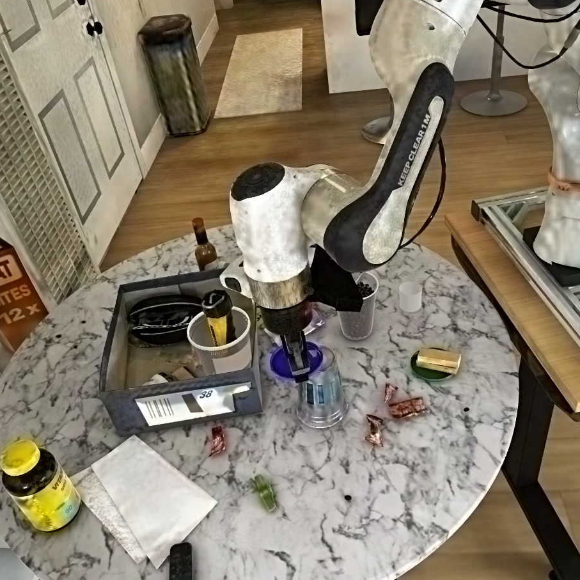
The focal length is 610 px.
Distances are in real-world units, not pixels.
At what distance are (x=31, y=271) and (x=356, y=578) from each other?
1598 mm

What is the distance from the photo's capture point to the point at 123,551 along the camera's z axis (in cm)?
94.2

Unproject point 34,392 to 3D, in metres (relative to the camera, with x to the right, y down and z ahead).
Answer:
(-0.518, 0.208, 1.245)

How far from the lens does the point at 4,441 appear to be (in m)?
1.152

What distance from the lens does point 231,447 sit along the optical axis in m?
1.071

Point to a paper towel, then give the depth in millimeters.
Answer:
[103,506], 1009 millimeters

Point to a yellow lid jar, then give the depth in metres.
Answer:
(54, 506), 0.948 metres

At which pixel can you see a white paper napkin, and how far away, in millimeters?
(155, 489), 1019 millimeters

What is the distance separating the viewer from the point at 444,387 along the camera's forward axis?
3.658 feet

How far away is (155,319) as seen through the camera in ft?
4.346

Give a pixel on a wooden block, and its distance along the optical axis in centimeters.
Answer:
[424,354], 113.9 centimeters

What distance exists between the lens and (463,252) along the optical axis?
1422 millimetres

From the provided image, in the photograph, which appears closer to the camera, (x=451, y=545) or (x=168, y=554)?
(x=168, y=554)

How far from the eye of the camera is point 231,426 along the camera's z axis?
1108mm

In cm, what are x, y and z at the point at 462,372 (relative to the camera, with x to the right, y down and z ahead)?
(32.4, 15.5, 113.7)

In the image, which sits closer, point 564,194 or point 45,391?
point 564,194

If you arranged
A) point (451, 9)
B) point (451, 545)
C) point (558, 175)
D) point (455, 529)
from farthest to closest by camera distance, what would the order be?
1. point (451, 545)
2. point (558, 175)
3. point (455, 529)
4. point (451, 9)

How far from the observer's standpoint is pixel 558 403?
42.50 inches

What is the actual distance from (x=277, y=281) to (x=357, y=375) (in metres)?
0.440

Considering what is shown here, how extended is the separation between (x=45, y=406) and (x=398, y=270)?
809mm

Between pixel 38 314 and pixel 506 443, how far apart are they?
112.5 centimetres
